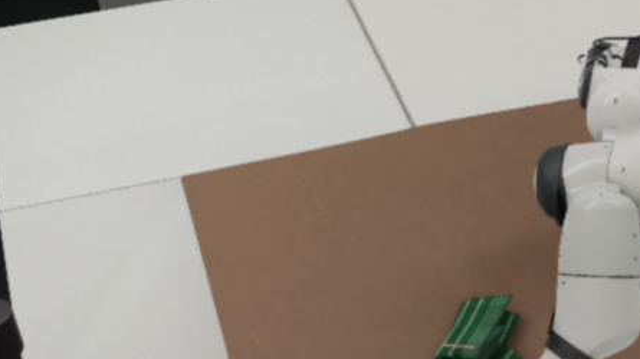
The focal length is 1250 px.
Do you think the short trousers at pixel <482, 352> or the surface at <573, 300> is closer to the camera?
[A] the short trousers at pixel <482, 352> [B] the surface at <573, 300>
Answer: [B]
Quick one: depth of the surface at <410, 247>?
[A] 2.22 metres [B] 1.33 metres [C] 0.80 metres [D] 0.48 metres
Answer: [A]
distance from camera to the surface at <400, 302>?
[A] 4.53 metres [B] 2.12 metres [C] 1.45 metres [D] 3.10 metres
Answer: [B]
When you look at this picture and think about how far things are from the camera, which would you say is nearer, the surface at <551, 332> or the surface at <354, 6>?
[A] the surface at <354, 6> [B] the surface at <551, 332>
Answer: [B]
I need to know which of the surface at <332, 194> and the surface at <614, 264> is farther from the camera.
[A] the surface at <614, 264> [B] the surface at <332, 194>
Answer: [B]
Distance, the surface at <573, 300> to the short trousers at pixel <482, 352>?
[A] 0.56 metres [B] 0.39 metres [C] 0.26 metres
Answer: [B]
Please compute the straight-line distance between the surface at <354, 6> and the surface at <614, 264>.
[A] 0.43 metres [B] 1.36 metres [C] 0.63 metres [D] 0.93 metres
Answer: [B]
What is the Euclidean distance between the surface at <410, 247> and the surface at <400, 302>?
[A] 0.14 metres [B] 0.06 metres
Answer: [A]
